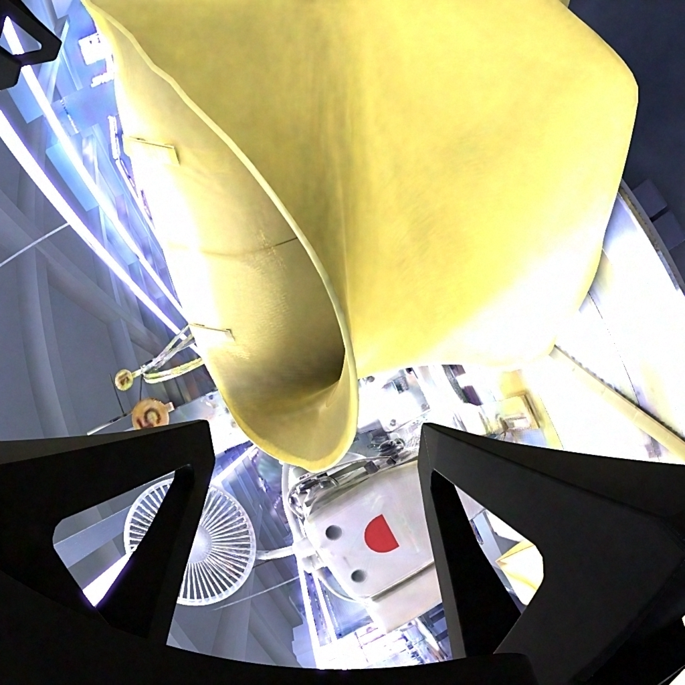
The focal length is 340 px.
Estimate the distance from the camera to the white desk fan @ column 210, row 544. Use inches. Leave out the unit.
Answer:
16.3
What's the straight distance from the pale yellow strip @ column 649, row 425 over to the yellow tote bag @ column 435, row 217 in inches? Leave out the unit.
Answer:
9.3
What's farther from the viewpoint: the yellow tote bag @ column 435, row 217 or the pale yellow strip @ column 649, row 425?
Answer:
pale yellow strip
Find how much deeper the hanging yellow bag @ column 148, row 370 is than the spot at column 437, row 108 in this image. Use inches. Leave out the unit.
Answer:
33.2
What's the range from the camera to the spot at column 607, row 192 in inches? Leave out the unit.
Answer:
5.9
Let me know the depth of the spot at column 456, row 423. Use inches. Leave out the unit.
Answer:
16.9
